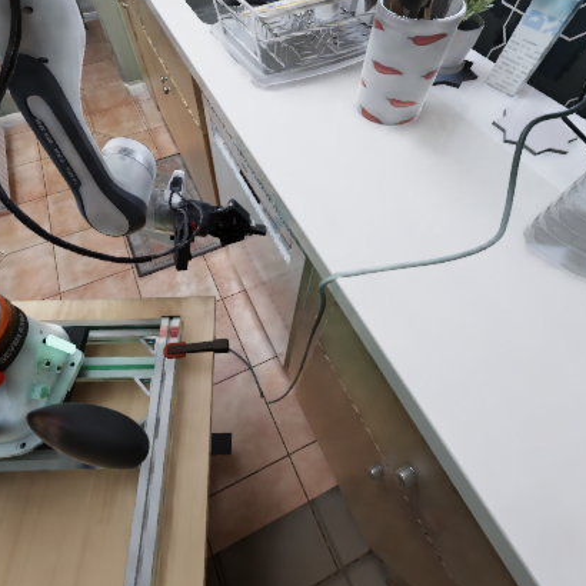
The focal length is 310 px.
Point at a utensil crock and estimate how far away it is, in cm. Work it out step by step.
Location: (393, 72)
Endpoints: (367, 48), (441, 64)
Size in the image = sqrt((441 - 367)^2 + (64 - 48)^2) = 76 px
Real size: about 12.9 cm
Distance from the camera = focal length * real size / size in the image = 310 * 12.9 / 76 = 52.6 cm
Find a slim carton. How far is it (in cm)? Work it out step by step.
Location: (549, 16)
Endpoints: (517, 26), (549, 49)
Size in the image = sqrt((549 - 517)^2 + (49 - 26)^2) = 39 px
Real size: about 7.5 cm
Distance from the camera = focal length * real size / size in the image = 310 * 7.5 / 39 = 59.6 cm
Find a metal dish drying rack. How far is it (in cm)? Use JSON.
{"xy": [253, 32], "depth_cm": 63.8}
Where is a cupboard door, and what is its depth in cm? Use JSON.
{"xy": [410, 553], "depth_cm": 61.6}
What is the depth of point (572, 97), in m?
0.625
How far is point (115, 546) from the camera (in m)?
0.471
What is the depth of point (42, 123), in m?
0.378
